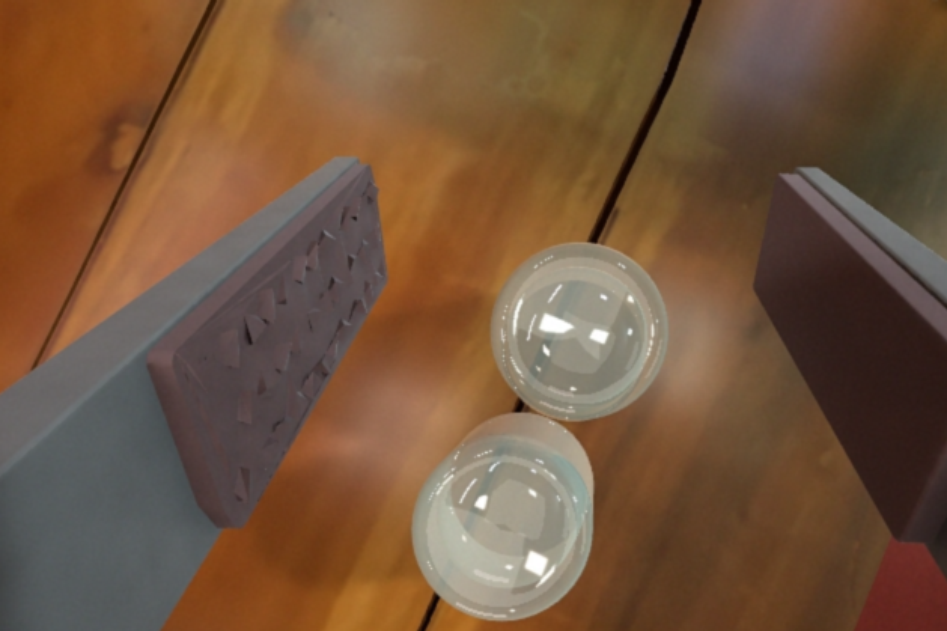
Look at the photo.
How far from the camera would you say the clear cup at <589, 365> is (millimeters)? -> 140 mm
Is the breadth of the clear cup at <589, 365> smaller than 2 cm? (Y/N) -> N
